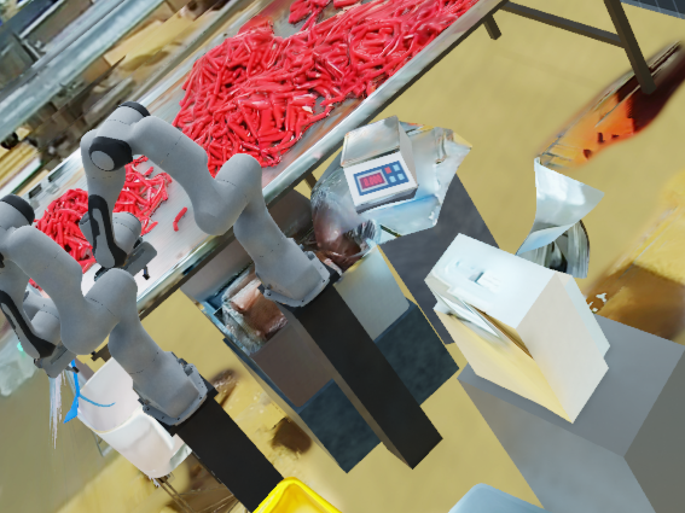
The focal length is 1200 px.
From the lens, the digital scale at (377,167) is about 12.0 ft away.
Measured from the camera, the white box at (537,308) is 8.4 ft away.
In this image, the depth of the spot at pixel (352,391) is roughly 11.8 ft.
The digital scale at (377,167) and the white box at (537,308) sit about 3.9 ft from each other.
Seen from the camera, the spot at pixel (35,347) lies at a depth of 10.7 ft.
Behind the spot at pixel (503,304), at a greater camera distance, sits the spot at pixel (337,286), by 3.5 ft.
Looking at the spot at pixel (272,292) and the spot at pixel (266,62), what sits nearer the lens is the spot at pixel (272,292).
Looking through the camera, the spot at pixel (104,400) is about 12.1 ft away.
